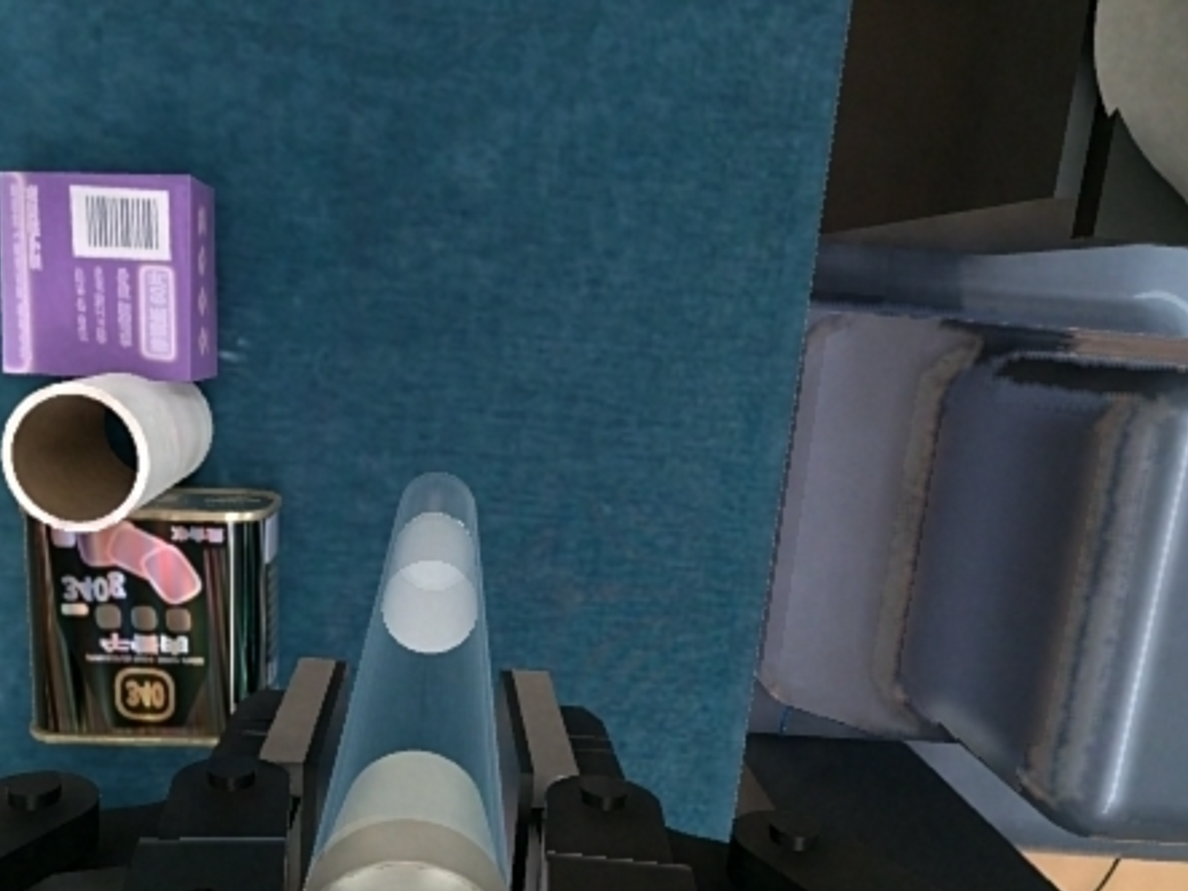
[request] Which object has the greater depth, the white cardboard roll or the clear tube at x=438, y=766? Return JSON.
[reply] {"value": "white cardboard roll"}
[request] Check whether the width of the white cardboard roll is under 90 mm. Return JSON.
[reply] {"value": true}
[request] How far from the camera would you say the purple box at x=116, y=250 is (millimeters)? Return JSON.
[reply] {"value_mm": 382}
